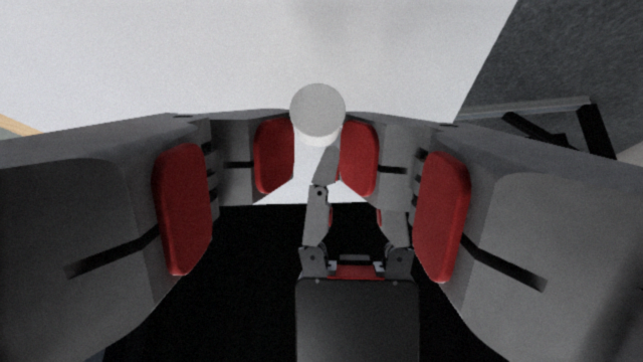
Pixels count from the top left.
farther from viewpoint pixel (99, 339) vs pixel (155, 329) ... Pixel (155, 329)
depth at pixel (104, 112) ... 30 centimeters
pixel (338, 19) / pixel (270, 280) distance ... 159 centimeters
front-most of pixel (270, 280), pixel (338, 19) ... Pixel (338, 19)
pixel (475, 229) depth from viewpoint ... 5 centimeters
